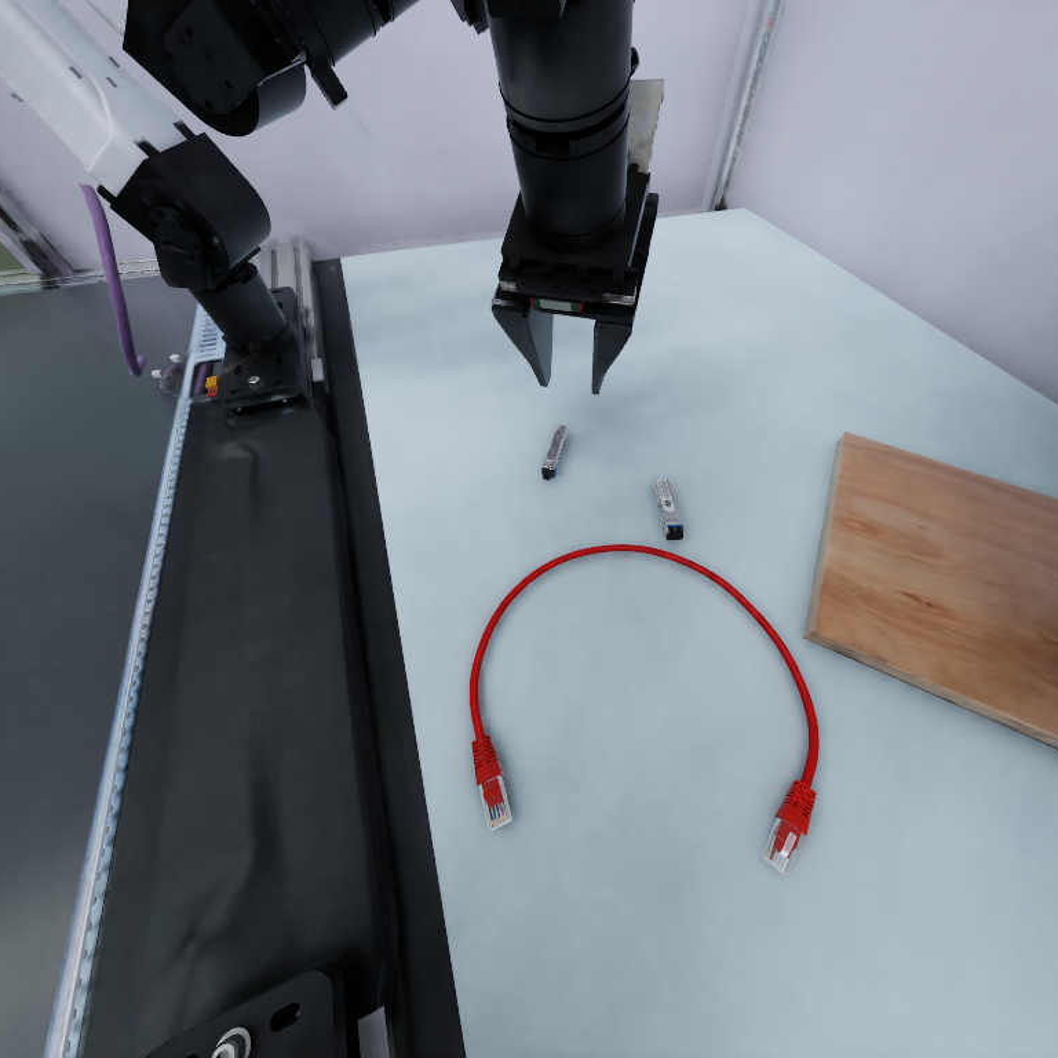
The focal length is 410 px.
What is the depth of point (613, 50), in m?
0.156
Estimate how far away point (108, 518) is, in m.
0.328
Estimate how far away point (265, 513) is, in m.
0.332
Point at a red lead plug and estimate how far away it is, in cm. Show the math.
Position in the image: (792, 816)
Edge pixels: (776, 868), (804, 784)
Span in the image = sqrt((804 - 776)**2 + (868 - 784)**2) = 89 px
Physical span ~ 4.5 cm
Distance = focal length * physical span / span in the image = 410 * 4.5 / 89 = 20.7 cm
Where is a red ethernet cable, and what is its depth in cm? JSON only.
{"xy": [475, 667], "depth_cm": 26.3}
